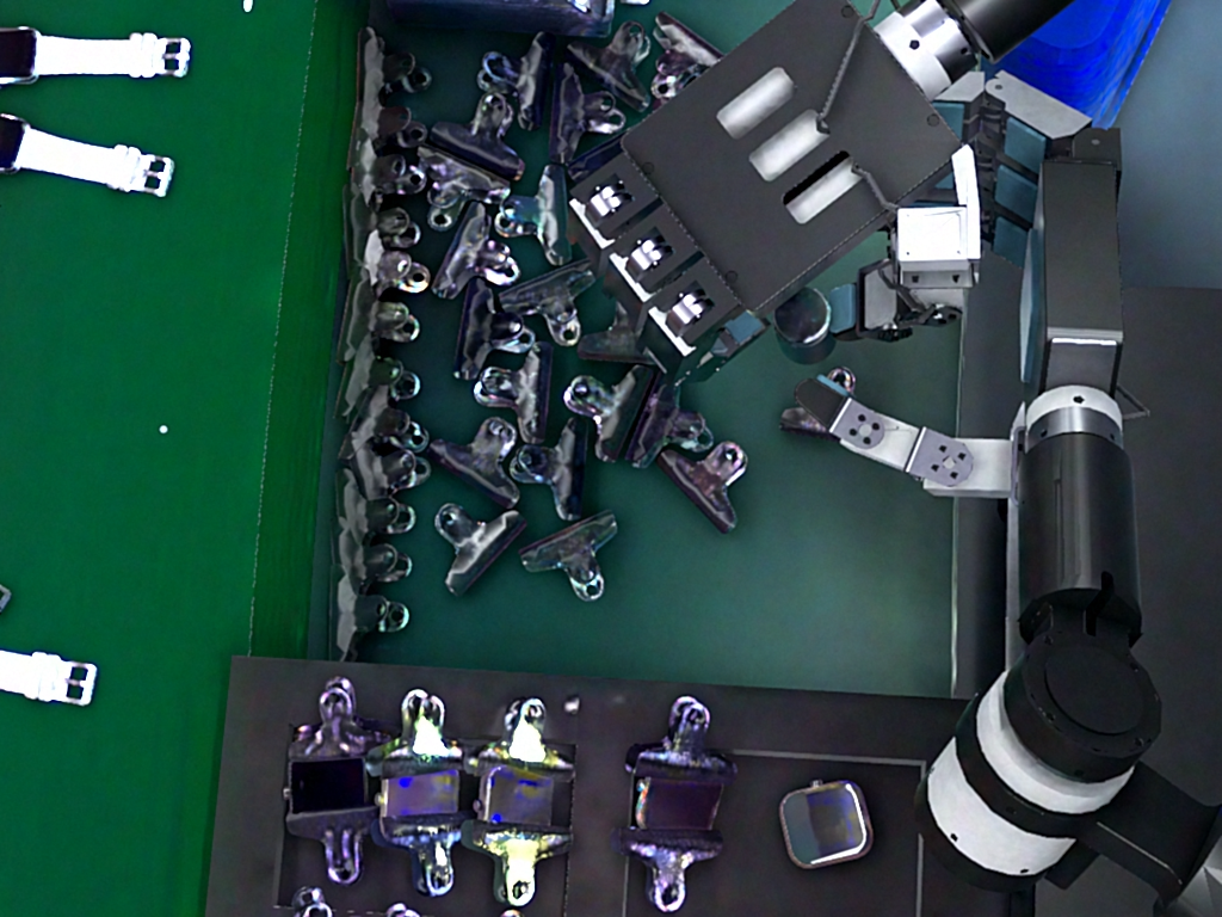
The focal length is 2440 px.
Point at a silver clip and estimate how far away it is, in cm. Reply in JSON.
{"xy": [464, 141], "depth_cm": 135.5}
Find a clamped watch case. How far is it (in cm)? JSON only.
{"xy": [501, 824], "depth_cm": 123.1}
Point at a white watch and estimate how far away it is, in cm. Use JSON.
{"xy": [49, 151], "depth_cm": 137.5}
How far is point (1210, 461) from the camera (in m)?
1.68
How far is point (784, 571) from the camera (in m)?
1.31
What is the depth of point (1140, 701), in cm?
98.1
